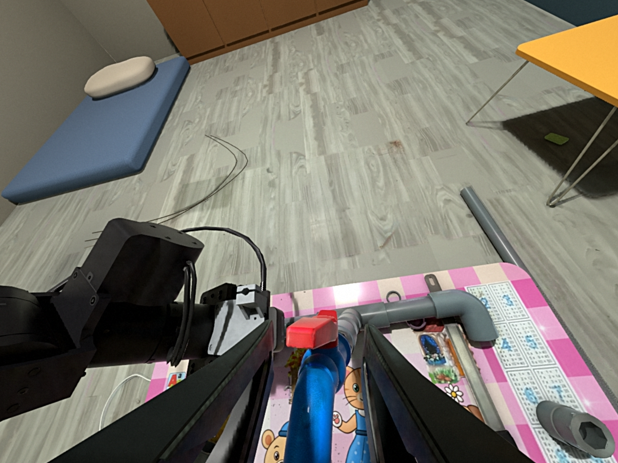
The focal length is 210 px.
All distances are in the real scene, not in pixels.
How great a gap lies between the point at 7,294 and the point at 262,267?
0.183 meters

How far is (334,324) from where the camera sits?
11.8 cm

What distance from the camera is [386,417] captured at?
69 mm

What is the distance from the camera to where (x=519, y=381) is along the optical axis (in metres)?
0.237

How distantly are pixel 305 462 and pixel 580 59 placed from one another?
3.020ft

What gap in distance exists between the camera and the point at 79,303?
0.162 m

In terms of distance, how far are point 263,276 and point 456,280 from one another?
279mm

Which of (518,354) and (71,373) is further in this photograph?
(518,354)

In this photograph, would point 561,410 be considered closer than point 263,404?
No

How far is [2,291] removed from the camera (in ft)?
0.495

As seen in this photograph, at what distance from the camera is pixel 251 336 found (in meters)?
0.077

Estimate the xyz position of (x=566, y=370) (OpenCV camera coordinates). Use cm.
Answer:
(29.9, 16.0, 23.1)

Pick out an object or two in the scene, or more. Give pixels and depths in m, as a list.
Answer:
- gray coupling [588,437]: 0.191 m
- hacksaw blade [461,346]: 0.263 m
- gray pipe [495,233]: 0.555 m

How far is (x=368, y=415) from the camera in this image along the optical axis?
0.232 feet

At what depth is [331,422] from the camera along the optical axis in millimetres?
95

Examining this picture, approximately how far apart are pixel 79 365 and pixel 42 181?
1.800m

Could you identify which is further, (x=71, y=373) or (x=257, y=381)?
(x=71, y=373)

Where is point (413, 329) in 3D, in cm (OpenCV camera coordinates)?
(14.8, 13.7, 28.9)
